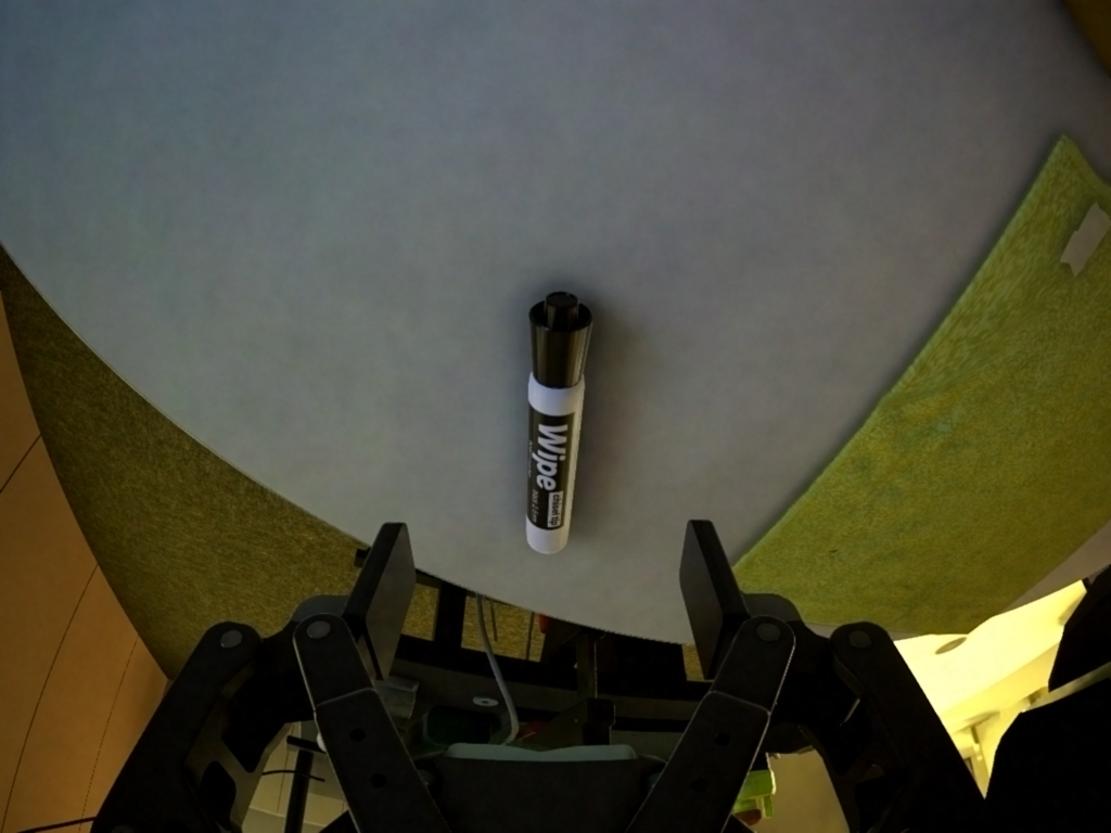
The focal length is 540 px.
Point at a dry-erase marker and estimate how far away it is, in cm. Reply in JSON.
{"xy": [562, 424], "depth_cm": 17.8}
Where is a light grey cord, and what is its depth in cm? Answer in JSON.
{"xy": [494, 667], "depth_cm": 32.7}
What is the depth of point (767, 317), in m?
0.171
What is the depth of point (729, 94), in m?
0.123
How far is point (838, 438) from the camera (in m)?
0.210
